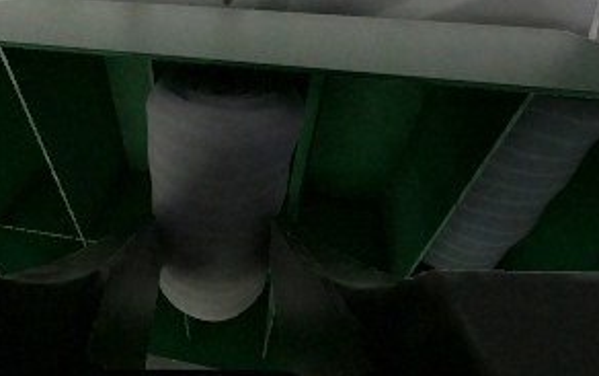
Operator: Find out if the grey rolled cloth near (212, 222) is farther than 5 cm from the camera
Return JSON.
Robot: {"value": true}
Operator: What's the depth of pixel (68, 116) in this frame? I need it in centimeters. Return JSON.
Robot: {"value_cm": 15}
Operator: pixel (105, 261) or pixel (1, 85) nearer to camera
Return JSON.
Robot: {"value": "pixel (105, 261)"}
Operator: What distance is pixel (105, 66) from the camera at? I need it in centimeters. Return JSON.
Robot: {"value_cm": 18}
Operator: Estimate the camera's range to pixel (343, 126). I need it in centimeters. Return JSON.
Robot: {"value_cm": 21}
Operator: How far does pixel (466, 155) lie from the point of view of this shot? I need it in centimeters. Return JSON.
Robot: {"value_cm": 15}
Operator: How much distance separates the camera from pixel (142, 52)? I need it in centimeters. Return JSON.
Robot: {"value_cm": 10}
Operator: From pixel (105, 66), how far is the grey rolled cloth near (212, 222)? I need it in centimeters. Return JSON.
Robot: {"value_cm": 14}
